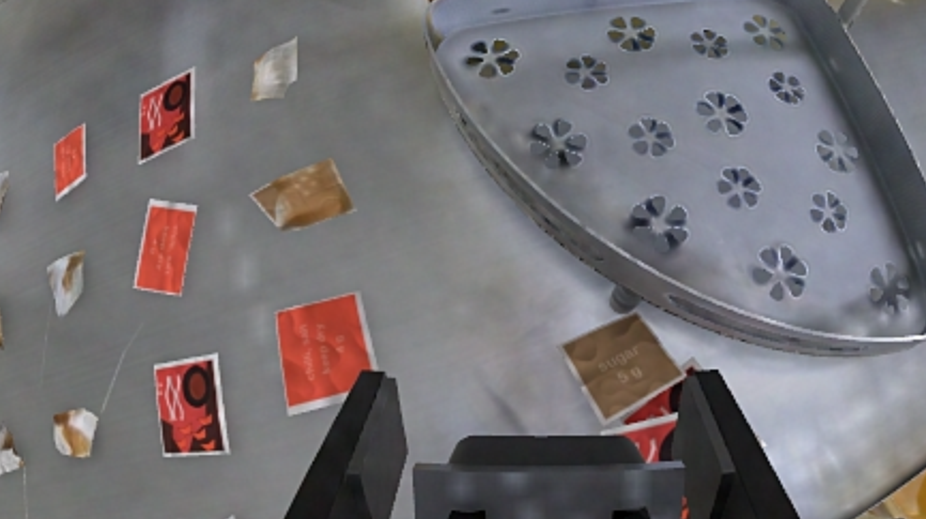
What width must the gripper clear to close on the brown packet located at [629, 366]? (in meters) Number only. 0.044
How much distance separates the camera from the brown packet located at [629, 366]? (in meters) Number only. 0.249
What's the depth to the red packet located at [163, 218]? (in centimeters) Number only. 27.8
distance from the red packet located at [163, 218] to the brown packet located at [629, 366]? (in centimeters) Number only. 27.9
